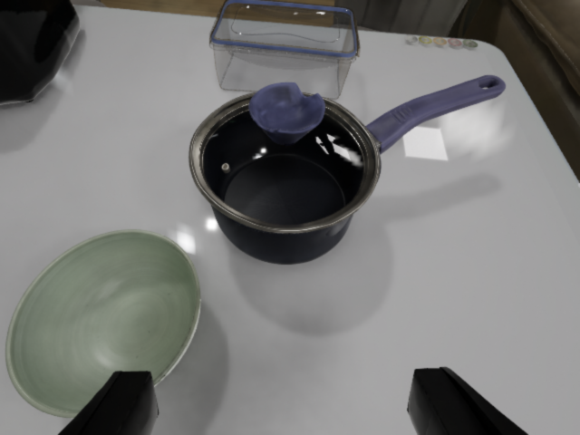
The glass pot lid near (253, 139) — depth in mm? Approx. 233 millimeters.
Is it the spot at pixel (48, 72) or the spot at pixel (318, 248) that's farther from the camera? The spot at pixel (48, 72).
Is it more than 33 millimeters from the camera to the spot at pixel (115, 417)? Write 1 for yes and 0 for no. 1
What's farther from the viewpoint: the clear rectangular kitchenware near (274, 27) or the dark blue saucepan near (424, 110)? The clear rectangular kitchenware.
Could you check if the green bowl near (130, 326) is closer to the camera than 200 millimeters? Write 1 for yes and 0 for no. 0
Tell me how far into the scene the spot at pixel (142, 234) sits, measured from the camera. In mm, please. Approx. 241 millimeters.
Tell me which of the spot at pixel (29, 304) and the spot at pixel (376, 2) is more distant from the lens. The spot at pixel (376, 2).
